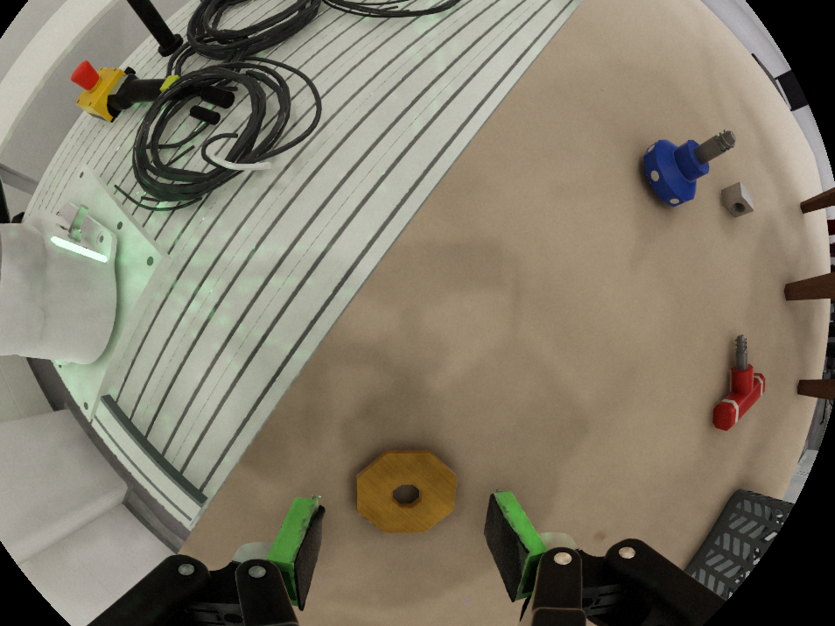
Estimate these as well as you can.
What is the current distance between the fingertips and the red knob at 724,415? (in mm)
about 206 mm
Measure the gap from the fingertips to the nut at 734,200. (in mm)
about 283 mm
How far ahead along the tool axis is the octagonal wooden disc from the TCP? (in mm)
about 12 mm
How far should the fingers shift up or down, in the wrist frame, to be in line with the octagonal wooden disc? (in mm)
up: 8 mm
